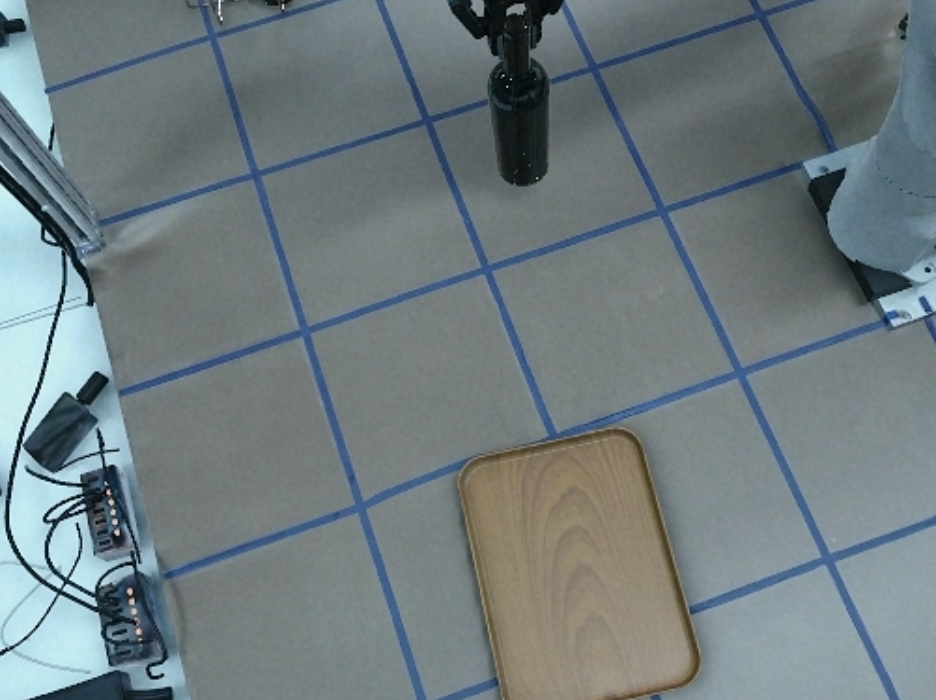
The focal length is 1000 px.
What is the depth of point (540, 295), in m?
1.246
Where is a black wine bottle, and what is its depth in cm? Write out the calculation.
Position in the image: (525, 105)
Edge pixels: (487, 99), (549, 99)
Apparent size = 549 - 487 = 62 px
True size ≈ 6.9 cm
Distance from the camera = focal length × true size / apparent size = 1000 × 6.9 / 62 = 111.3 cm
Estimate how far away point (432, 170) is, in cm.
131.5
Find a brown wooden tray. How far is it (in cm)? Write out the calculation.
Position in the image: (581, 600)
Edge pixels: (480, 595), (672, 553)
Apparent size = √((672 - 480)² + (595 - 553)²) = 197 px
True size ≈ 22.0 cm
Distance from the camera = focal length × true size / apparent size = 1000 × 22.0 / 197 = 111.7 cm
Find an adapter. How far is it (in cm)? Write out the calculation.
Position in the image: (77, 419)
Edge pixels: (36, 460), (106, 375)
Apparent size = √((106 - 36)² + (460 - 375)²) = 110 px
True size ≈ 13.6 cm
Distance from the camera = focal length × true size / apparent size = 1000 × 13.6 / 110 = 123.6 cm
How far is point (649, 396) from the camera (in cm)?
119.4
